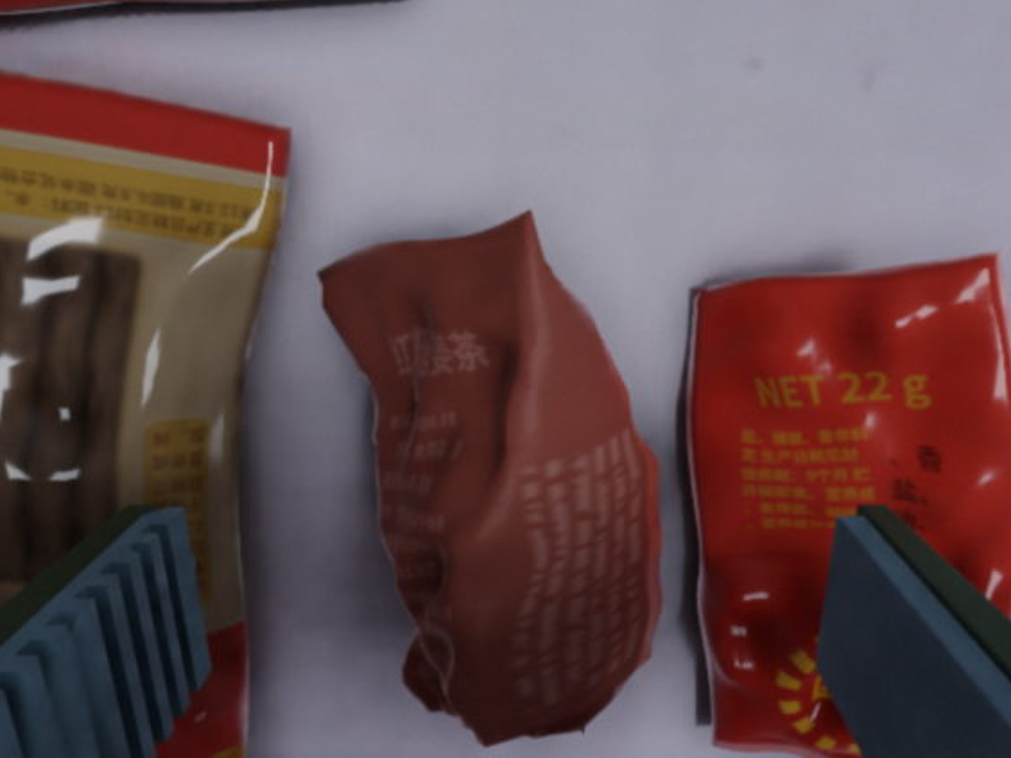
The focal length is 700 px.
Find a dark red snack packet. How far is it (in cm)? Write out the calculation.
Position in the image: (499, 375)
Edge pixels: (459, 236), (564, 732)
Span in the image = sqrt((564 - 459)^2 + (732 - 236)^2) = 507 px
Real span ≈ 7.4 cm
Distance from the camera = focal length * real span / span in the image = 700 * 7.4 / 507 = 10.2 cm
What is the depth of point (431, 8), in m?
0.12
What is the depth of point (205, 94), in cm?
11.4
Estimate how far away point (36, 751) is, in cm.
6.0
